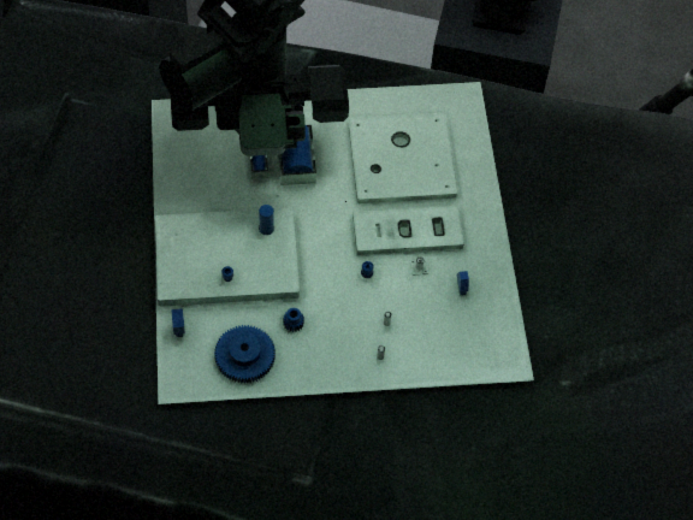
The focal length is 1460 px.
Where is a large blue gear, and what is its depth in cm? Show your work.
Position in the image: (242, 348)
Edge pixels: (214, 354), (275, 354)
Size in the image = 275 - 214 = 61 px
Actual size ≈ 6.2 cm
Distance from the camera = focal length · actual size / size in the image = 1460 · 6.2 / 61 = 148.4 cm
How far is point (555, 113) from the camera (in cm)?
169.0
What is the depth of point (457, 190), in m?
1.624
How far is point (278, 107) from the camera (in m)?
1.491
